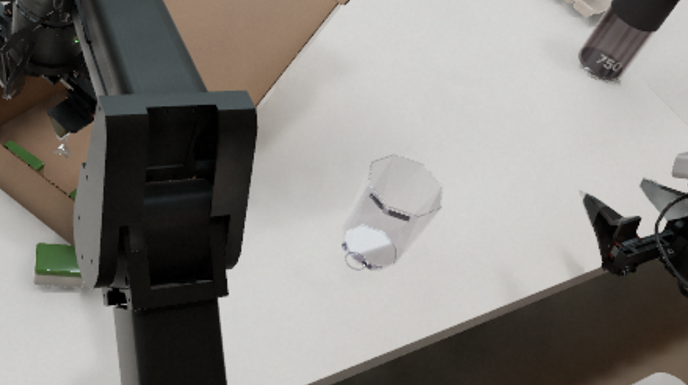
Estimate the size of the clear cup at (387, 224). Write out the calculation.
True span ~ 12.0 cm
Edge pixels: (368, 269), (416, 161)
Span in pixels = sqrt((416 - 368)**2 + (269 - 161)**2) = 118 px
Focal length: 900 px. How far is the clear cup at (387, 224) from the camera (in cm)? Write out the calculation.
Distance = focal length * true span / span in pixels = 900 * 12.0 / 118 = 91.5 cm
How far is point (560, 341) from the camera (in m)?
2.006
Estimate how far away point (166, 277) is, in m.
0.512
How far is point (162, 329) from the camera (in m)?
0.500
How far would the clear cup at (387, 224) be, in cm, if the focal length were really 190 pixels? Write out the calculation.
Distance = focal length * true span / span in pixels = 190 * 12.0 / 118 = 19.3 cm
